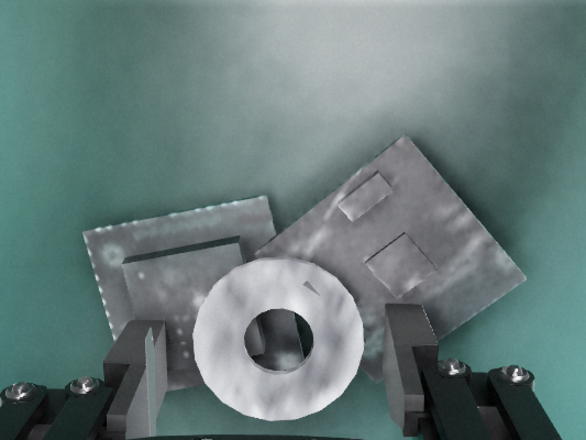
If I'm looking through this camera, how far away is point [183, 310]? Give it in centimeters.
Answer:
16.9 centimeters
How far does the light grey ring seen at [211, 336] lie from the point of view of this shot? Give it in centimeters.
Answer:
16.6 centimeters
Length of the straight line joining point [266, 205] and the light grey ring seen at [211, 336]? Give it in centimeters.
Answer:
2.8 centimeters
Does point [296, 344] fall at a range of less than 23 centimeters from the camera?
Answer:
Yes
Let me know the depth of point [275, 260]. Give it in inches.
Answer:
6.4 inches
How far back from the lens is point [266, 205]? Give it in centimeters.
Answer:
16.7 centimeters
